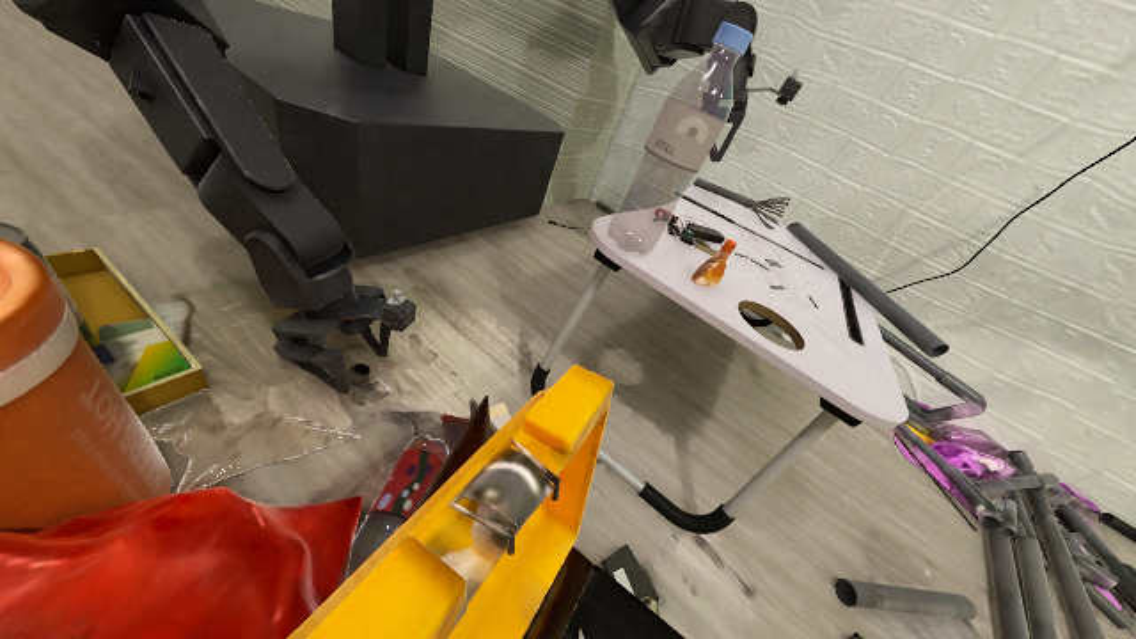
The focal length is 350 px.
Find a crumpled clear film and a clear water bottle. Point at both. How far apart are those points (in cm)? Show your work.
Crumpled clear film: pixel (197, 433), depth ≈ 34.4 cm
Clear water bottle: pixel (636, 220), depth ≈ 37.9 cm
Offset in the image plane ≈ 48.5 cm
Depth offset = 37.9 − 34.4 = 3.5 cm
Straight-line distance = √(offset in the image plane² + depth offset²) = √(48.5² + 3.5²) = 48.6 cm
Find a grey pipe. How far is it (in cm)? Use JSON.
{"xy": [1097, 577], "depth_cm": 64.7}
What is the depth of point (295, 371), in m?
0.442
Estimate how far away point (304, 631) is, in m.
0.104
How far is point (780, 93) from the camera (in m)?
0.544
